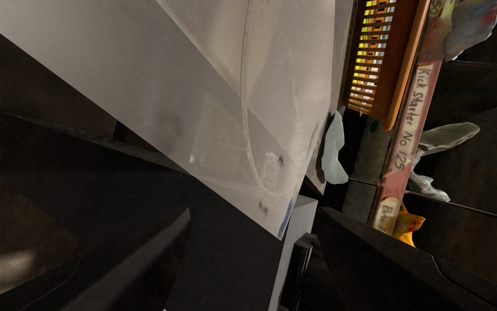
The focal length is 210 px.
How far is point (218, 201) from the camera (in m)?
0.205
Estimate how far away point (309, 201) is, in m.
0.250
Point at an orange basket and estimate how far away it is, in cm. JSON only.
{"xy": [401, 58], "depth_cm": 21.6}
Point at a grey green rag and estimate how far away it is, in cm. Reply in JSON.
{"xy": [335, 128], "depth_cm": 21.3}
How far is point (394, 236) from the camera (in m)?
0.355
